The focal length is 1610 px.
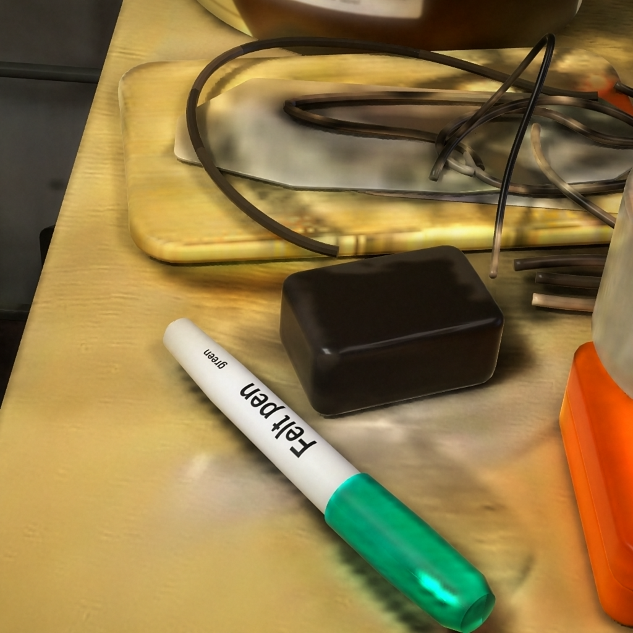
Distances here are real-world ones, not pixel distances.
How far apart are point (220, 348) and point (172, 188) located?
0.09 meters

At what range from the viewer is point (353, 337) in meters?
0.47

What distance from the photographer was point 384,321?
18.56 inches

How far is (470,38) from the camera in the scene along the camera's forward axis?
632mm

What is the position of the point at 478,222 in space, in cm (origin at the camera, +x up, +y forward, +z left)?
(3.2, 54.4, -5.5)

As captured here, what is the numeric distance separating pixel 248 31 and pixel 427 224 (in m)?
0.15

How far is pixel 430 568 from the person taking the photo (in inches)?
16.23

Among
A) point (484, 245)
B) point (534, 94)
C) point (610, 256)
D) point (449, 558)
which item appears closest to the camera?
point (449, 558)

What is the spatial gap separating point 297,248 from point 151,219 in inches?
1.94

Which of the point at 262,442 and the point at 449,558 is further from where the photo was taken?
the point at 262,442

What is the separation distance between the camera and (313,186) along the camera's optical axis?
549 mm

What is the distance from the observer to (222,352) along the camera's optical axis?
47.7 cm

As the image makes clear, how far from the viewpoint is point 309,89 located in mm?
596

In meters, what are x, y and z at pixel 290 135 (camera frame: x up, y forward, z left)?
(0.065, 0.572, 0.009)

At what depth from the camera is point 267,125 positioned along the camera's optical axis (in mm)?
576

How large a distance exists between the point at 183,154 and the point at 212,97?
0.139ft

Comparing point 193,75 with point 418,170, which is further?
point 193,75

